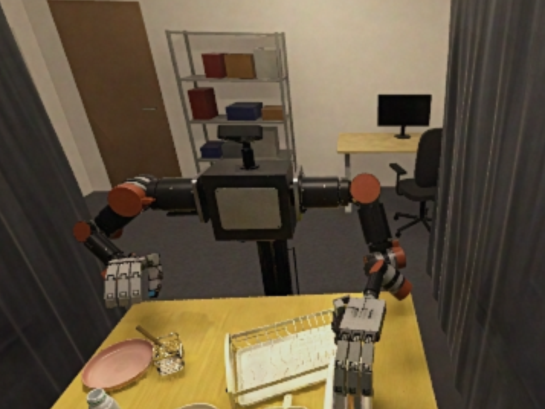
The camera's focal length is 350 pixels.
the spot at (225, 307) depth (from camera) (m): 1.6
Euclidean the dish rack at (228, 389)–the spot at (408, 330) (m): 0.7
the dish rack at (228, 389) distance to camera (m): 1.1
